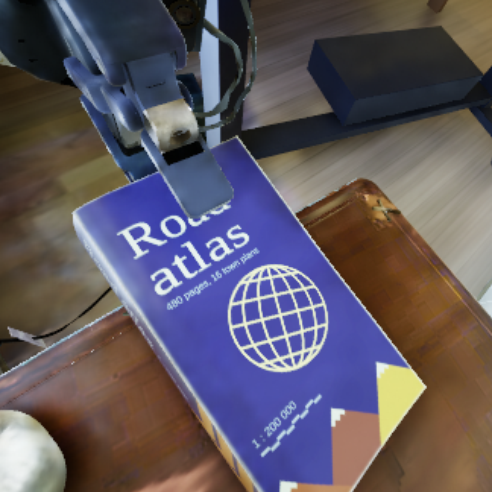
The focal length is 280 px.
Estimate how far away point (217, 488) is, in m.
0.152
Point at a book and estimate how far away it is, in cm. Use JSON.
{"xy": [245, 324], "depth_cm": 14.8}
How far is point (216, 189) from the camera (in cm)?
11.5
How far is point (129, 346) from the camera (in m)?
0.170
